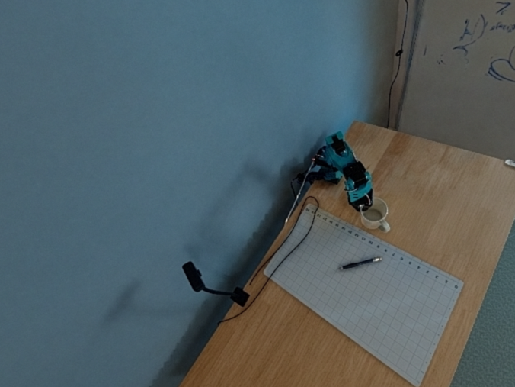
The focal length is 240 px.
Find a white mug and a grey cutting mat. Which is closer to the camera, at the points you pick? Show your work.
White mug: at (380, 207), depth ≈ 76.0 cm
Grey cutting mat: at (395, 324), depth ≈ 67.0 cm
Depths: 67.0 < 76.0
Closer: grey cutting mat
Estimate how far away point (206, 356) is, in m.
0.78
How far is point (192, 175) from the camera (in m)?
0.62
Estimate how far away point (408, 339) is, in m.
0.65
